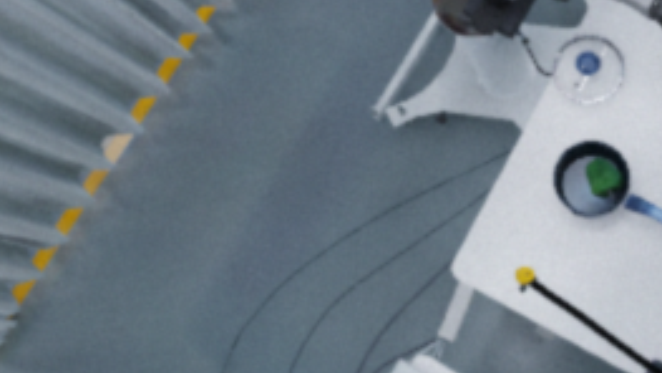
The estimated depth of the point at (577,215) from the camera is 2.07 m.
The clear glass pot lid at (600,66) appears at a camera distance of 2.07 m.
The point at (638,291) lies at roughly 2.01 m from the camera.
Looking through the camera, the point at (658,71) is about 2.08 m away.
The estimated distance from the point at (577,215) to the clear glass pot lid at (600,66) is 0.35 m.
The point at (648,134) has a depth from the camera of 2.06 m.
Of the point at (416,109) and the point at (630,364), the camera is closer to the point at (630,364).
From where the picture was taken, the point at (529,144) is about 2.14 m away.
